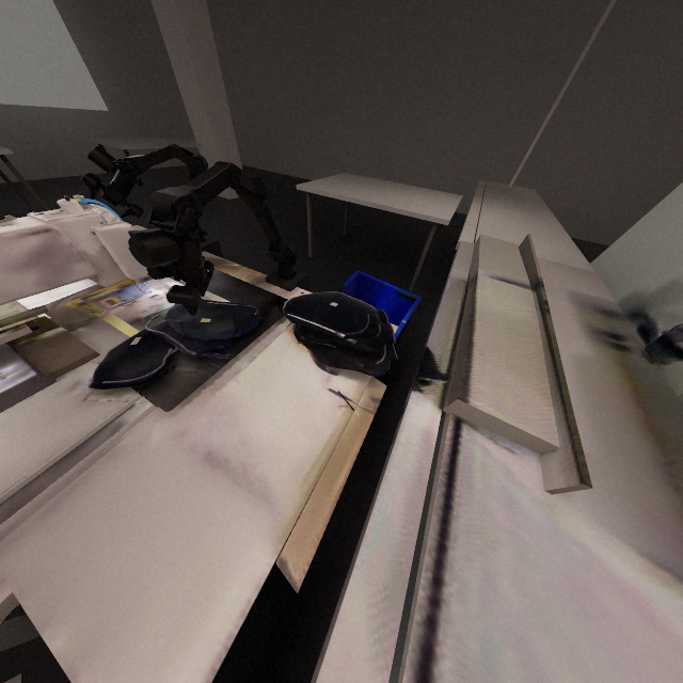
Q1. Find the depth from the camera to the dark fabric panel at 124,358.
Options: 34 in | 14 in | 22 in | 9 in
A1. 22 in

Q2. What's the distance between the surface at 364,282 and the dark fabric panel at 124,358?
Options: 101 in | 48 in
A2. 48 in

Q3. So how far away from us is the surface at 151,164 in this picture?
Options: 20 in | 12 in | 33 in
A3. 33 in

